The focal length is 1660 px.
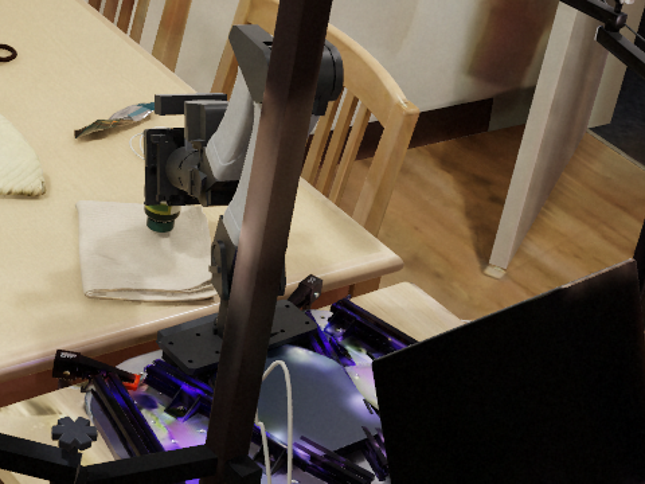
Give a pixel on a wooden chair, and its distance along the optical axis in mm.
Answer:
[393,102], 2594 mm

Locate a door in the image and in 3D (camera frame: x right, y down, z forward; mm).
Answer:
(571, 53), at (557, -422, 3698)

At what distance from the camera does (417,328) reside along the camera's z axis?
86.43 inches

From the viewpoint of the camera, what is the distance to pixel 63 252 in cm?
223.5

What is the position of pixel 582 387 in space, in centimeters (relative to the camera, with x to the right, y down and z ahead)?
(26.5, 14.8, 168.4)

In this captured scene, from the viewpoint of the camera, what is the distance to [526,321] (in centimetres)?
163.0

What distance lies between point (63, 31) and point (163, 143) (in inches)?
28.82

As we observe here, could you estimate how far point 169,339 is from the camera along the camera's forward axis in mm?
1989

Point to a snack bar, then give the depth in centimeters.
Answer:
(121, 116), 256.2 centimeters

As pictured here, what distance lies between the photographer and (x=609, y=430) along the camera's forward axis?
1.71m

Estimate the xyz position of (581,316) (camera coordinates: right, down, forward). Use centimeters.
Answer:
(26.3, 7.6, 168.1)

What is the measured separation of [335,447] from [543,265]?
2134 mm

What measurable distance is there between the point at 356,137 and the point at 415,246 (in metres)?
1.26

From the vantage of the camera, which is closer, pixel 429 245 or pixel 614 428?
pixel 614 428

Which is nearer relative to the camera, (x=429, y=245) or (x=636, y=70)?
(x=636, y=70)

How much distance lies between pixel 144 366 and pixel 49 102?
0.72 m

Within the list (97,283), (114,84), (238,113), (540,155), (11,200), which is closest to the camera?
(238,113)

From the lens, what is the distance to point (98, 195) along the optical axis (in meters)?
2.38

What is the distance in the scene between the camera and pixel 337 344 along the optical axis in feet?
6.84

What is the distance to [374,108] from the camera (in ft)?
8.68
